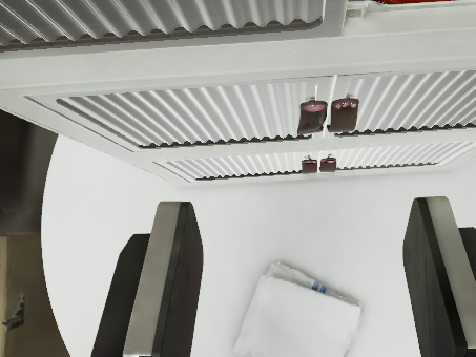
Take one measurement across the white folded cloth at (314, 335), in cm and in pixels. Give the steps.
Actual span ≈ 17.4 cm
Opposite edges: (250, 306), (351, 352)
Apparent span = √((351 − 250)² + (352 − 306)²) = 111 px
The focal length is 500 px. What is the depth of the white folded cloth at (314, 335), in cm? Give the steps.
Distance from the camera = focal length × actual span / apparent span = 500 × 17.4 / 111 = 78.4 cm
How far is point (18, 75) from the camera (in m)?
0.274
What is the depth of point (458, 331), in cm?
8.1
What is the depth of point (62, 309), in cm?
80.4
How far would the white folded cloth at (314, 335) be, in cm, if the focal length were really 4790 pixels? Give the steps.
Distance from the camera = focal length × actual span / apparent span = 4790 × 17.4 / 111 = 750.9 cm
